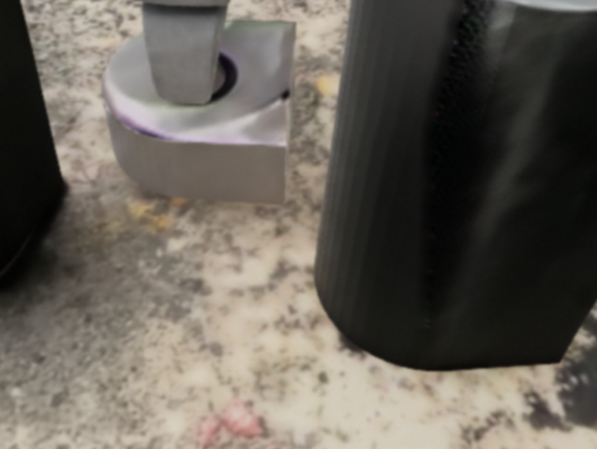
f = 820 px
**Pick the nearer of the spot at pixel (x=145, y=12) and the spot at pixel (x=241, y=104).
[a] the spot at pixel (x=145, y=12) [b] the spot at pixel (x=241, y=104)**
[a] the spot at pixel (x=145, y=12)

**Pick the nearer of the spot at pixel (x=19, y=12) and the spot at pixel (x=436, y=175).
[a] the spot at pixel (x=19, y=12) [b] the spot at pixel (x=436, y=175)**
[b] the spot at pixel (x=436, y=175)

**Pick the nearer of the spot at pixel (x=280, y=123) and the spot at pixel (x=564, y=288).
[a] the spot at pixel (x=280, y=123) [b] the spot at pixel (x=564, y=288)**
[b] the spot at pixel (x=564, y=288)

**Next, the distance between the spot at pixel (x=564, y=288) and the spot at pixel (x=280, y=123).
[a] 10.1 cm [b] 20.9 cm [c] 43.3 cm [d] 89.8 cm**
[b] 20.9 cm

**I'd like the distance from the camera to the spot at pixel (x=570, y=255).
[a] 45.8 cm [b] 24.1 cm**
[a] 45.8 cm

**How far is it from the spot at pixel (x=241, y=104) over to the spot at pixel (x=570, y=255)?
[a] 24.2 cm [b] 35.9 cm**
[a] 24.2 cm

